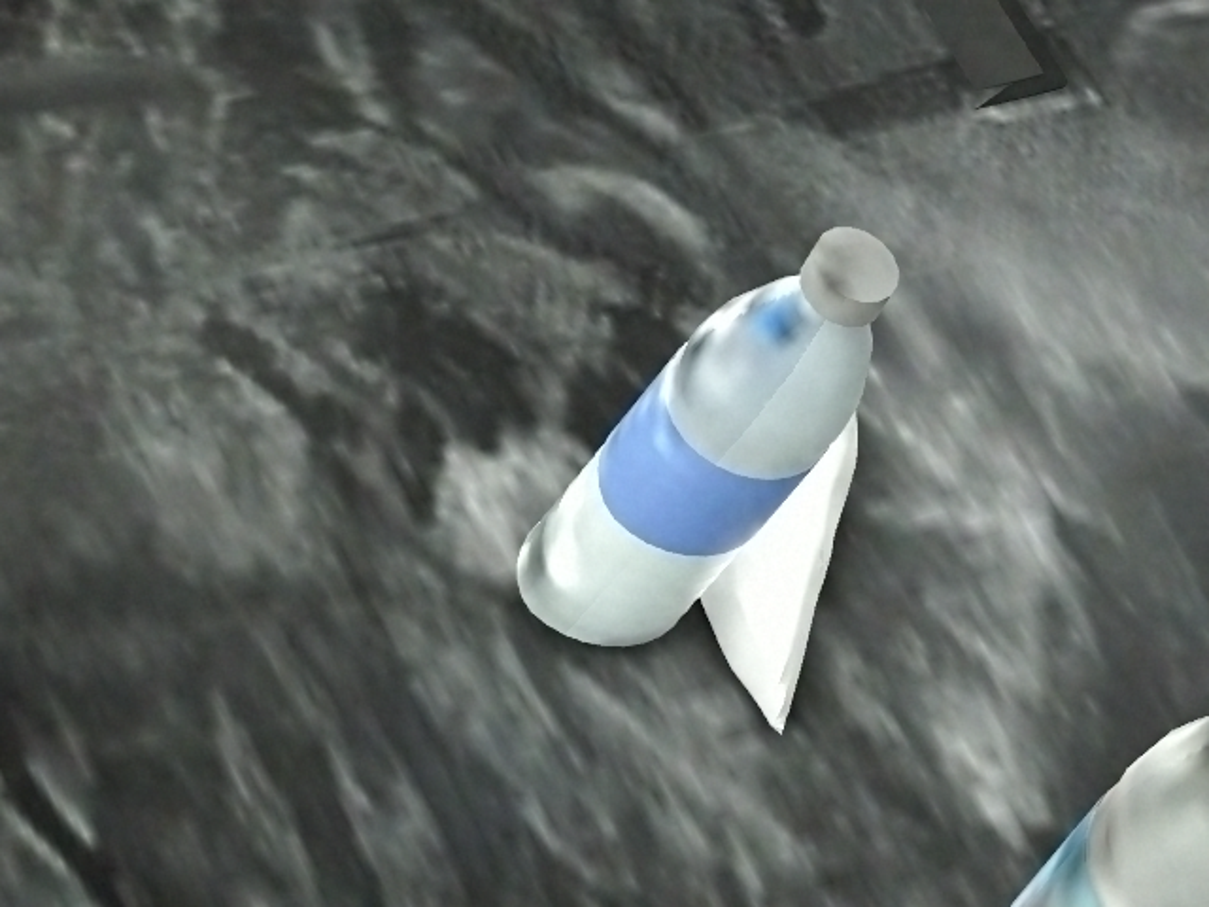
Determine the physical width of the small water bottle located at (713, 422). (in meters)
Looks like 0.06 m.
i need the depth for the small water bottle located at (713, 422)
(in meters)
I'd estimate 1.53 m.
